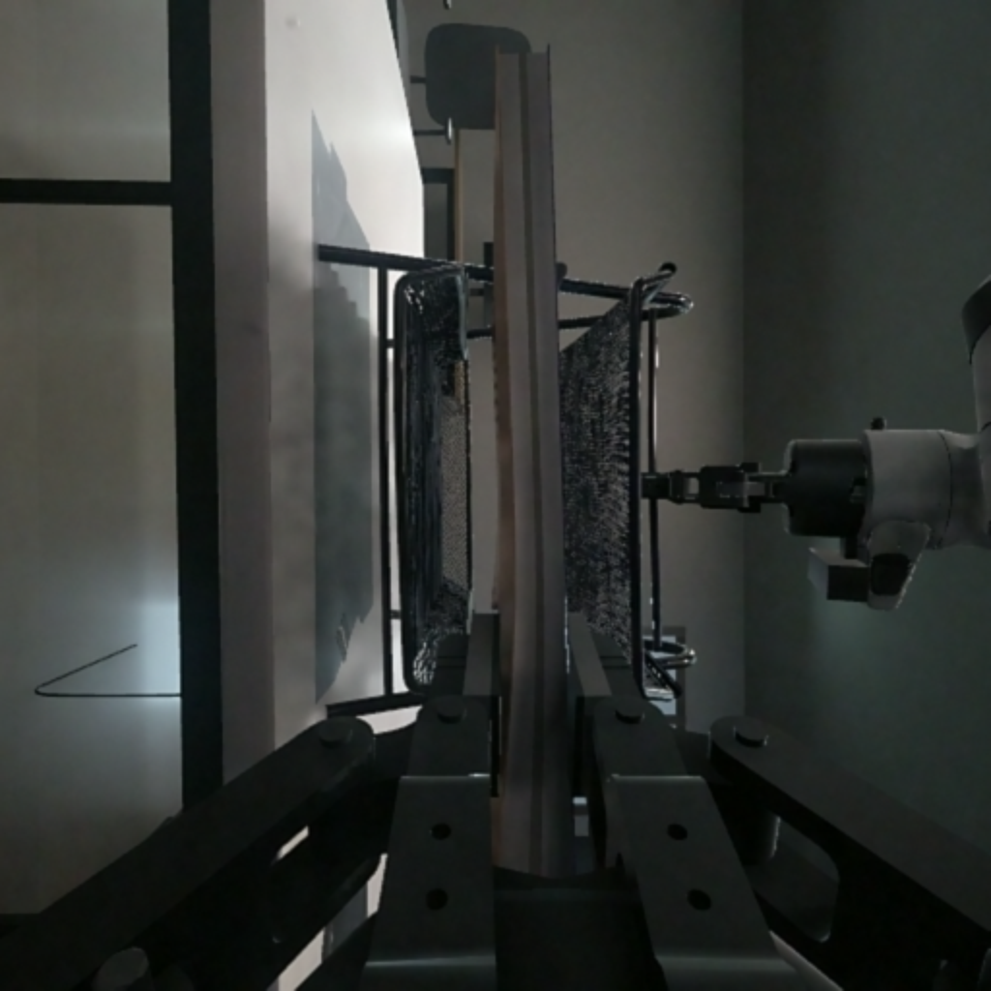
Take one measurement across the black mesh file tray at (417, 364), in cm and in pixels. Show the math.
Actual size ~ 27.2 cm
Opposite edges: (405, 255), (412, 706)
Apparent size = sqrt((412 - 405)**2 + (706 - 255)**2) = 451 px
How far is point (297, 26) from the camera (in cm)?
32.8
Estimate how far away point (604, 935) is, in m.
0.07
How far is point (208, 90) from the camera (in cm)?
31.8
